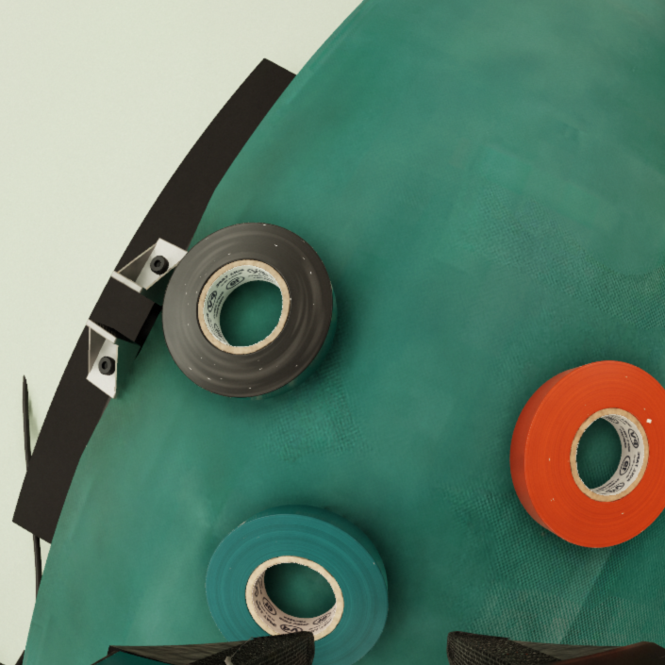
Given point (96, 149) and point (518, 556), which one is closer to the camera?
point (518, 556)

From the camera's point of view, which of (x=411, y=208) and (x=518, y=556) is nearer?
(x=518, y=556)

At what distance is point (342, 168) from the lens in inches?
7.70

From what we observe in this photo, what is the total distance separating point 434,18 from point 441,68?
0.05m

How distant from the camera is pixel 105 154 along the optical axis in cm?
32.3

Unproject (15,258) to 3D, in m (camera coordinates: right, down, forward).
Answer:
(-0.278, -0.063, 0.314)

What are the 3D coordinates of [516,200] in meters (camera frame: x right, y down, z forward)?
(0.084, -0.062, 0.184)

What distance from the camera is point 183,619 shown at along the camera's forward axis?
0.532 feet

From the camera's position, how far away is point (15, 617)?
0.25m

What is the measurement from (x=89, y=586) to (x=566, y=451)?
223 mm

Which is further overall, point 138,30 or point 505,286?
point 138,30

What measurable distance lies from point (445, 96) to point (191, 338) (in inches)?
6.67

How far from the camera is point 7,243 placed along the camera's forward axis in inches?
12.56

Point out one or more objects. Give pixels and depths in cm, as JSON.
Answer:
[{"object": "orange-red tape", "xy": [585, 395], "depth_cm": 14.6}, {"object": "black tape", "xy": [307, 348], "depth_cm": 16.1}, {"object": "green tape", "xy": [230, 567], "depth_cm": 14.8}]

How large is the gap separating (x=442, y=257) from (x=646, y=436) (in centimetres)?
11.5

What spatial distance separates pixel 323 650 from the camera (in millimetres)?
138

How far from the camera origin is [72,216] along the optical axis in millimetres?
314

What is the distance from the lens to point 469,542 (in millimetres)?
158
